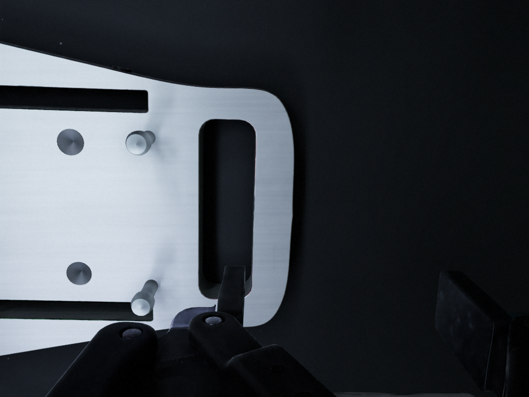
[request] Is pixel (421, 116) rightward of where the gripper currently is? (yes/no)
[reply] Yes
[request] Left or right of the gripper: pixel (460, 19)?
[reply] Right
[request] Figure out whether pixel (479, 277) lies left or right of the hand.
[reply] Right
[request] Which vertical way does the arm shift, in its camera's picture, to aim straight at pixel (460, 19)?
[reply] Up
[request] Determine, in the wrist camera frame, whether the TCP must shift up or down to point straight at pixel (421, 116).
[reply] Up
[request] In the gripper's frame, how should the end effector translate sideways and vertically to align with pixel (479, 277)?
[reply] 10.3 cm to the right / 4.2 cm down
